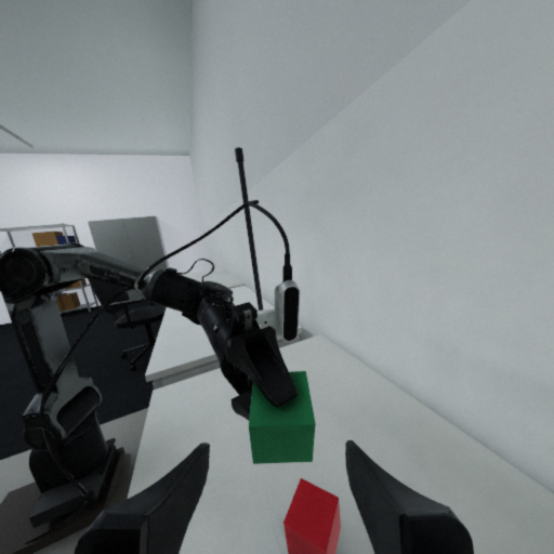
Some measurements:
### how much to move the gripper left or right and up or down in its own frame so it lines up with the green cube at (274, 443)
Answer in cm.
0.3 cm left / 1.0 cm down

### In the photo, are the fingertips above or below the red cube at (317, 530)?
above

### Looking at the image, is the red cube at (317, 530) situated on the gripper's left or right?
right

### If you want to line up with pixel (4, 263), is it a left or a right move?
left

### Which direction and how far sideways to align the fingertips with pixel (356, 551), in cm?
10.4 cm right

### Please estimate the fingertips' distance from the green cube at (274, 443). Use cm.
around 3.1 cm

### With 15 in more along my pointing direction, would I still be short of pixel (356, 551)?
no

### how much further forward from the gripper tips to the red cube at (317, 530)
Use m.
around 0.105 m

